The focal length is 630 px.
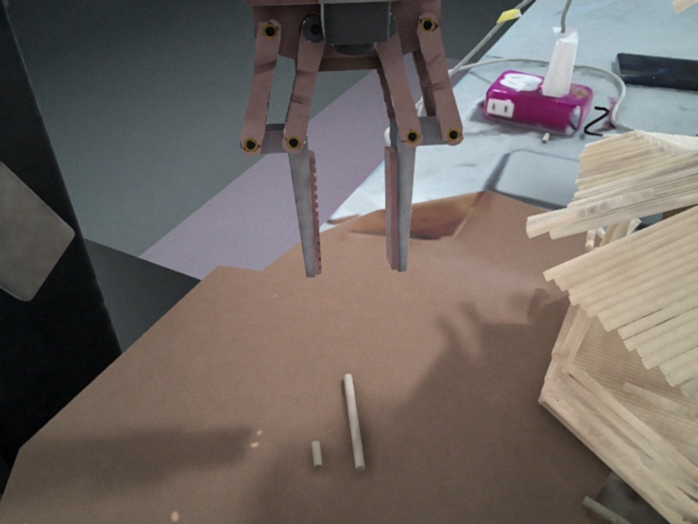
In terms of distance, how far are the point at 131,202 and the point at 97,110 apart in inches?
23.79

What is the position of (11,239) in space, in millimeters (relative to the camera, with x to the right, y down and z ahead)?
(-75, -5, 140)

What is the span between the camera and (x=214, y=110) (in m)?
2.043

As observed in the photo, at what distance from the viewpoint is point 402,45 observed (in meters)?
0.267

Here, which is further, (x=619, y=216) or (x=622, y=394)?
(x=622, y=394)

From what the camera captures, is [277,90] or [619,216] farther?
[277,90]

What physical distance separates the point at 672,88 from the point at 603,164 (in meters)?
0.410

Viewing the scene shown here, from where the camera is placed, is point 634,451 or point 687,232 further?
point 634,451

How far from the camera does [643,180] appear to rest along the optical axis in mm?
334

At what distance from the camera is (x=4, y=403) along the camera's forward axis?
1.645 ft

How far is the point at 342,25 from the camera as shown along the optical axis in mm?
226

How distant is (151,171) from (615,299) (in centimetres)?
164.1

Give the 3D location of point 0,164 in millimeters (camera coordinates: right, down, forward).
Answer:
(-73, -20, 131)

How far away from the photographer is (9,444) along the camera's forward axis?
1.713 ft

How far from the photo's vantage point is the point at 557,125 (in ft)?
1.979

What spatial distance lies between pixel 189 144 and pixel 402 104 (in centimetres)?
169.3

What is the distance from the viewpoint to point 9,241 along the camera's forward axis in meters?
0.140
